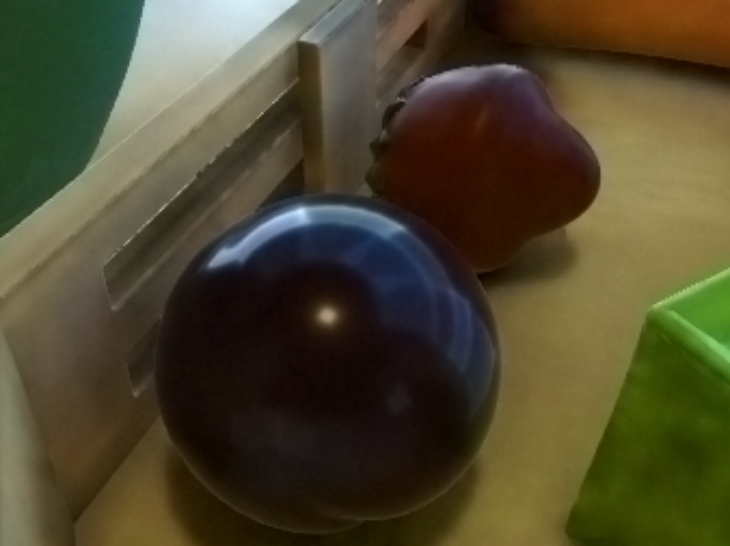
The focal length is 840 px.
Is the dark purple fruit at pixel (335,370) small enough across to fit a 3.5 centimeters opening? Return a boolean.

False

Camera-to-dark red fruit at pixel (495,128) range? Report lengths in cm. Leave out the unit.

16.7

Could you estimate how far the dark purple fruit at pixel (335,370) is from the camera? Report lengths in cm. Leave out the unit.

10.8

